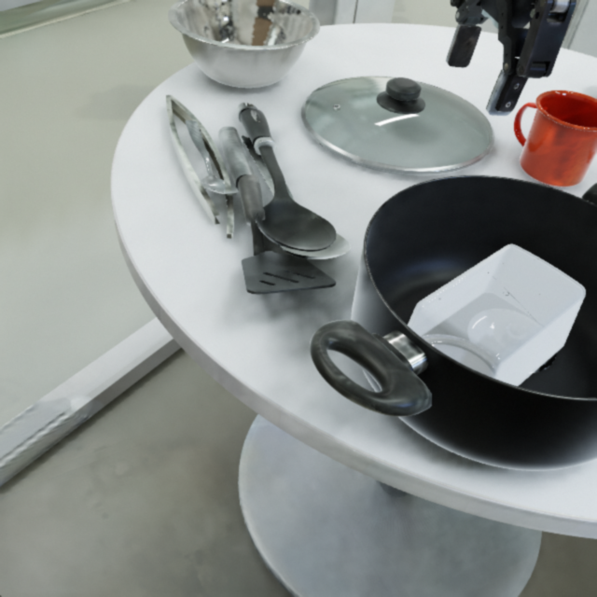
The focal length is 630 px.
The distance from the camera to the surface at [160, 489] comes out to 121.0 cm.
Taking depth into account, the slotted turner near [298, 271] and the red mug near [566, 155] are 37.3 cm apart.
In this image, the depth of the red mug near [566, 155] is roughly 71.6 cm.
In this photo, of the surface at [386, 304] and the surface at [228, 326], the more distant one is the surface at [228, 326].
Of the surface at [187, 367] and the slotted turner near [298, 271], the lower depth value goes to the slotted turner near [298, 271].
